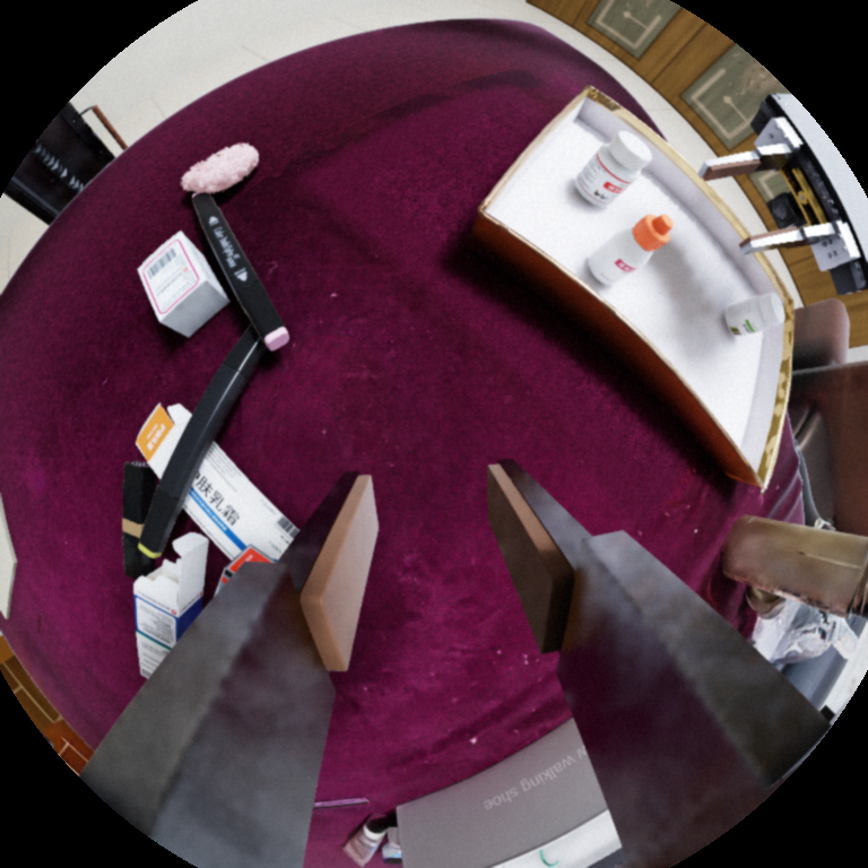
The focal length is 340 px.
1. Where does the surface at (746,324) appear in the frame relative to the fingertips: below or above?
In the frame, the surface at (746,324) is above the fingertips.
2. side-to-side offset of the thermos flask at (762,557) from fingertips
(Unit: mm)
Should be 285 mm right.
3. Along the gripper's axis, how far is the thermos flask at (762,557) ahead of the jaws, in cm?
6.5 cm along the approach axis.
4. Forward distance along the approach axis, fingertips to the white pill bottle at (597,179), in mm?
Roughly 134 mm.
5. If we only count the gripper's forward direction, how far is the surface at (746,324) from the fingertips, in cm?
About 13.6 cm along the axis.
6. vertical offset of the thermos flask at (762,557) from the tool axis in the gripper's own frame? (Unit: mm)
For the arm to point straight at the thermos flask at (762,557), its up/down shift in the gripper's own frame is 110 mm down.
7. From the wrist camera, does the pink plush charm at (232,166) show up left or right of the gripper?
Going by the photo, left.
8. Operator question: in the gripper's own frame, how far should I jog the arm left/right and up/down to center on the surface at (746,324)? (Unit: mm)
Aligning the claw with the surface at (746,324) in the gripper's own frame takes 291 mm right and 85 mm up.
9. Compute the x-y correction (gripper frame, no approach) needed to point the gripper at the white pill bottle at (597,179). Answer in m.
In the gripper's own frame, pointing the fingers straight at the white pill bottle at (597,179) calls for a shift of 0.125 m right and 0.175 m up.
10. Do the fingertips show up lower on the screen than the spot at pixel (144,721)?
No.
